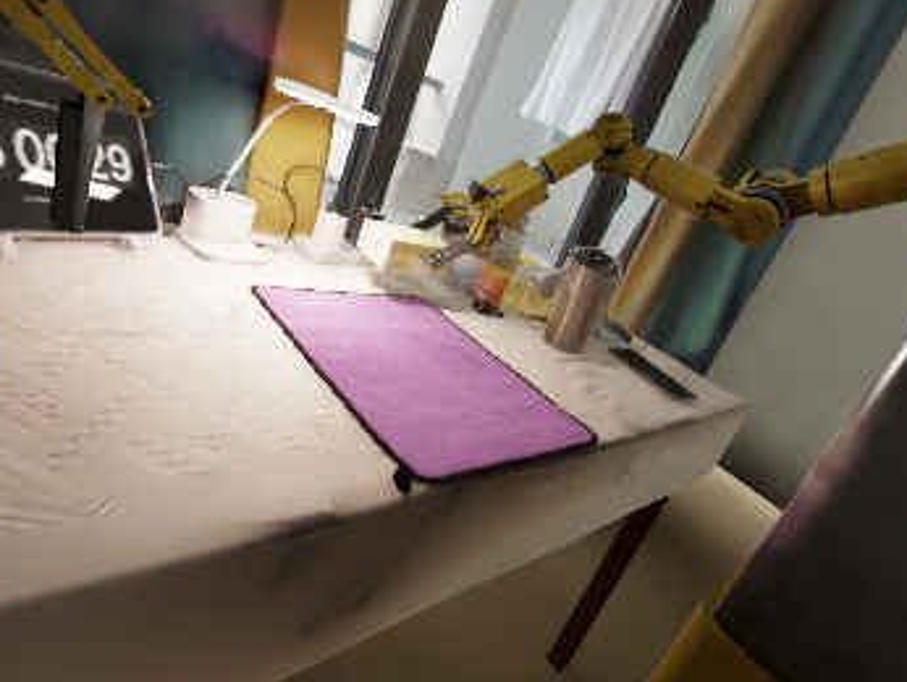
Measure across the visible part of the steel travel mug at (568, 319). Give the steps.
Real size ≈ 14.6 cm
Opposite edges: (554, 348), (593, 270)
Size in the image = √((593 − 554)² + (348 − 270)²) = 87 px
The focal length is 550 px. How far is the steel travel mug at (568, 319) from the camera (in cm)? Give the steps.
Depth = focal length × real size / size in the image = 550 × 14.6 / 87 = 92.3 cm
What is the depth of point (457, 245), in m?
0.846
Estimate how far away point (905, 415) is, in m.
0.326
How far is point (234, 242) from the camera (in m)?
0.792
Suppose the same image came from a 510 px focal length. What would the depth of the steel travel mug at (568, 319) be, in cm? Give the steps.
Depth = focal length × real size / size in the image = 510 × 14.6 / 87 = 85.6 cm
